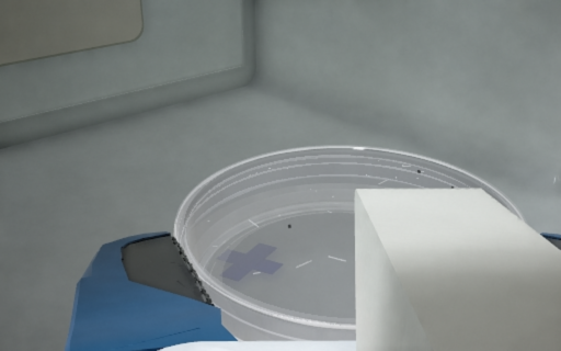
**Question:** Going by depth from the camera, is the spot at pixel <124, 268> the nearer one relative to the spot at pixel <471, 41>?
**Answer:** yes

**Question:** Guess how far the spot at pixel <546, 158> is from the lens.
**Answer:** 26.4 centimetres

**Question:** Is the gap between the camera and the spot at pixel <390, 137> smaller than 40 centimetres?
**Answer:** yes

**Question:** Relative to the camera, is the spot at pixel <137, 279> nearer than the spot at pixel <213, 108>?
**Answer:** yes

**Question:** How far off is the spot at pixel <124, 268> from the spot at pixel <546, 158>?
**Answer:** 19.8 centimetres

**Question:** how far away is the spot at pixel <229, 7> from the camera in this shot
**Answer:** 36.3 centimetres

